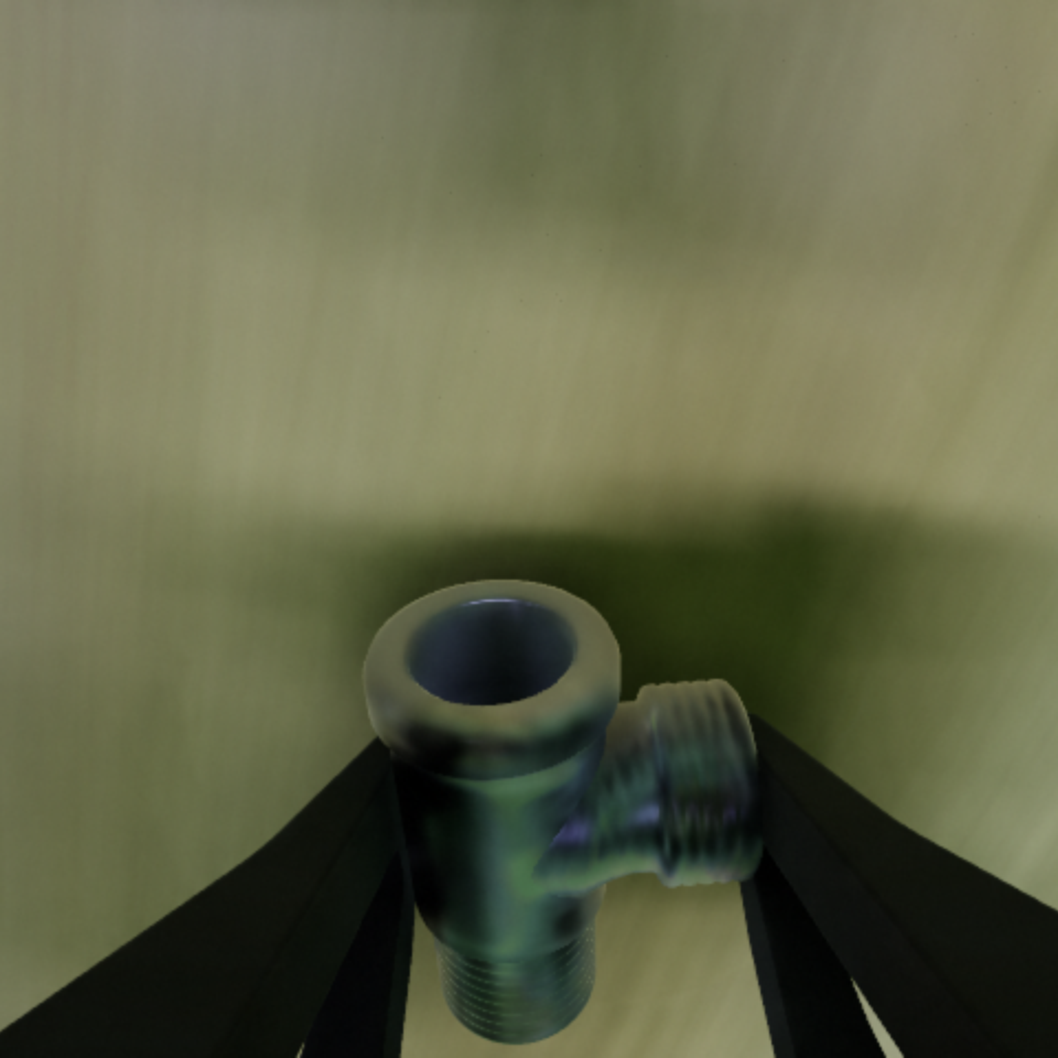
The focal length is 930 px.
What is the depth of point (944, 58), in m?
0.10
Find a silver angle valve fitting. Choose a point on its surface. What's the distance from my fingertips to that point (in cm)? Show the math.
Where the fingertips would meet: pixel (571, 759), depth ≈ 11.6 cm
Silver angle valve fitting: pixel (505, 768), depth ≈ 8.6 cm
Forward = object depth − fingertip depth = 8.6 − 11.6 = -3.0 cm
Right of the fingertips ≈ -0.7 cm
Down from the fingertips ≈ -0.7 cm
Total distance = √(forward² + right² + down²) = √((-3.0)² + (-0.7)² + (-0.7)²) = 3.2 cm
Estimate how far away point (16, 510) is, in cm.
11.9
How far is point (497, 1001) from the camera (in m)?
0.11
